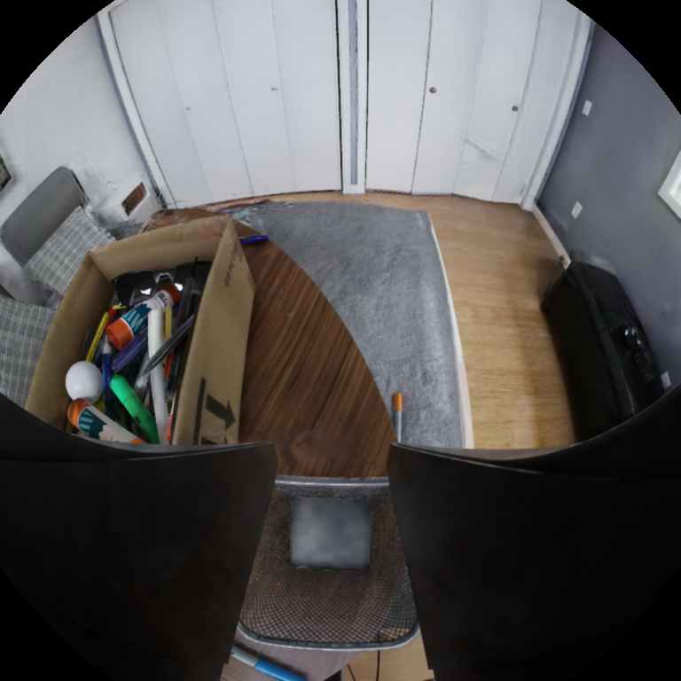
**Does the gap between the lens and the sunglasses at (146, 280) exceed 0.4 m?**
Nope.

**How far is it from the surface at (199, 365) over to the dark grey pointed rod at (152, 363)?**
About 0.047 m.

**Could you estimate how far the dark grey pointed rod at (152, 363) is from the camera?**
About 0.180 m.

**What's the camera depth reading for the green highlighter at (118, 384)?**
About 0.201 m.

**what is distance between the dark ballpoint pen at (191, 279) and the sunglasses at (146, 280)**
About 0.060 m.

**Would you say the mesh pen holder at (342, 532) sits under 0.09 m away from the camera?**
Nope.

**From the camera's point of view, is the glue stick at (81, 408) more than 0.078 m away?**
Yep.

